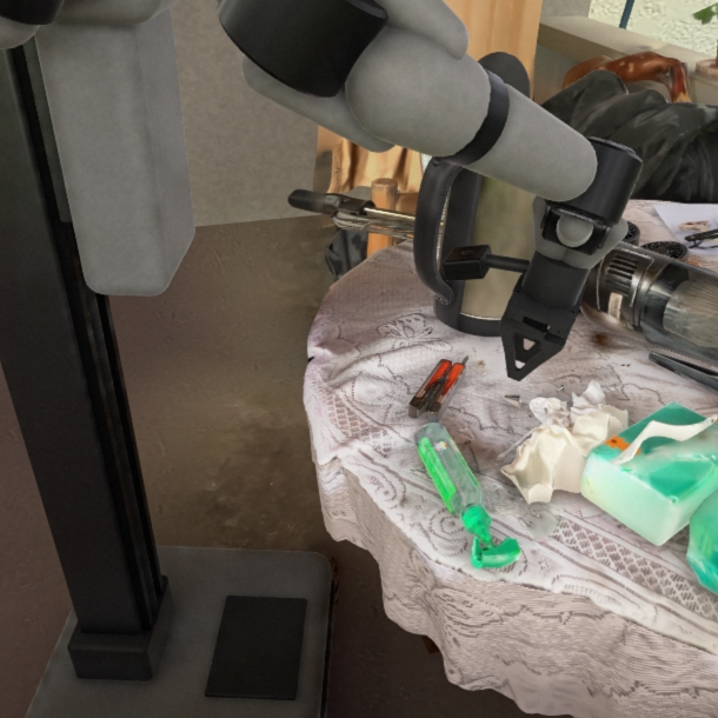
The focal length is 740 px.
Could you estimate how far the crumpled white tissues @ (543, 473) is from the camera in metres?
0.694 meters.

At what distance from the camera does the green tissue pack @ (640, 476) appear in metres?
0.645 meters.

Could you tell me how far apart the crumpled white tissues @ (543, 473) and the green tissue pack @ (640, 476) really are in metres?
0.089 meters.

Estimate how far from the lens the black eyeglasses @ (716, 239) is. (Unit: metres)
1.185 meters.

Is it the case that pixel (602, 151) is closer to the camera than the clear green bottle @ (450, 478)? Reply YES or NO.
YES.

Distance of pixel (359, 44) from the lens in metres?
0.429 meters.

